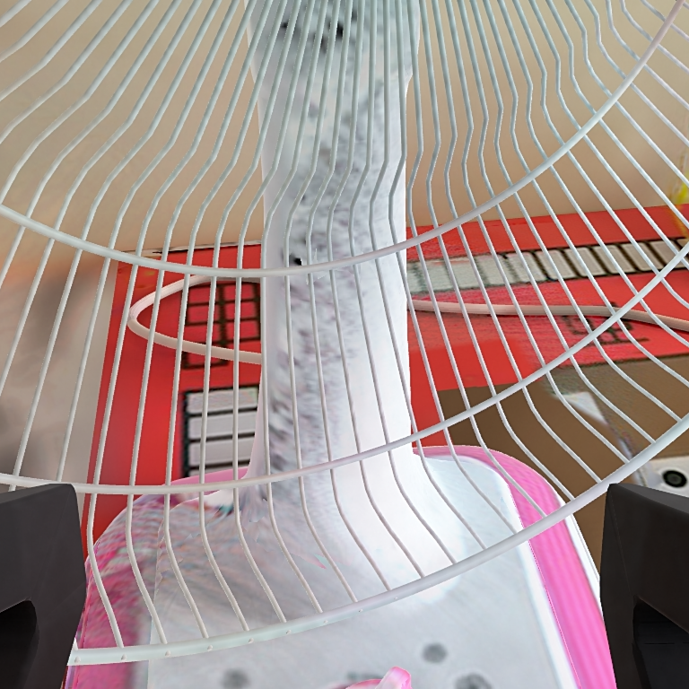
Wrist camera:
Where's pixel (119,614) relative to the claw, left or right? left
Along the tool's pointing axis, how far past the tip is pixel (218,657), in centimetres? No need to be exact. approx. 23 centimetres
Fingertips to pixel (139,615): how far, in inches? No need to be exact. approx. 13 inches
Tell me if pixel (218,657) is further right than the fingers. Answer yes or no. no
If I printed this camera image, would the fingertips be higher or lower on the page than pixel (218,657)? higher
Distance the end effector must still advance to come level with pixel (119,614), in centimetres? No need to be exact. approx. 26 centimetres
